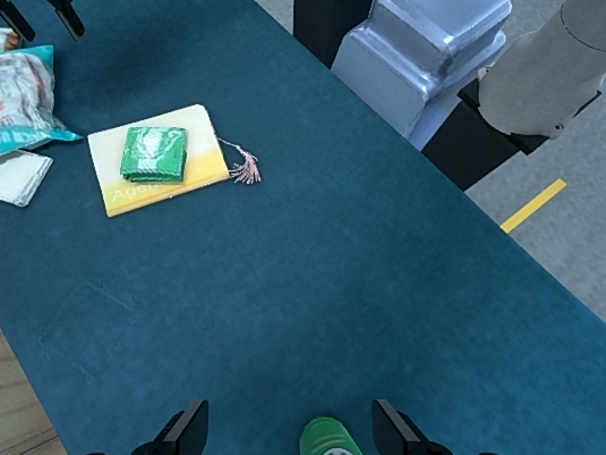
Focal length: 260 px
**The distance from the gripper fingertips to the green packet at (164, 152) is what? Round it.**
Distance from the claw tips to the green packet at (164, 152) is estimated at 43 cm.

**State whether the spot at pixel (178, 389) appears left or right of the gripper.**
Aligning the TCP with the spot at pixel (178, 389) requires a shift to the left.

**Say whether I should move up or down, in my camera's view, to point at the spot at pixel (162, 221).**
To point right at the spot at pixel (162, 221), the image-frame shift for the gripper is up.

**how much to nudge the hand left or right for the spot at pixel (336, 388)
Round it.**
The off-center distance of the spot at pixel (336, 388) from the gripper centerline is 7 cm to the right.

**Camera view: the spot at pixel (162, 221) left or right of the gripper?**
Measured against the claw, the spot at pixel (162, 221) lies left.

**Along the gripper's forward direction, how far do the fingertips have left to the spot at pixel (178, 389)? Round it.**
The gripper's remaining advance to be level with the spot at pixel (178, 389) is 24 cm.

